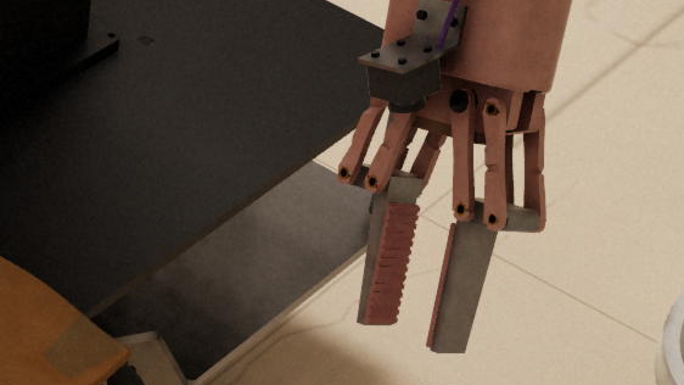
which one is more distant the surface at (1, 236) or the surface at (343, 216)

surface at (343, 216)

The surface at (309, 178) is how far from the camera in m? Digits only.

1.99

Work out how much farther the surface at (621, 61) lies from the camera than the surface at (374, 42) does. Give it in m. Digits only.

0.68

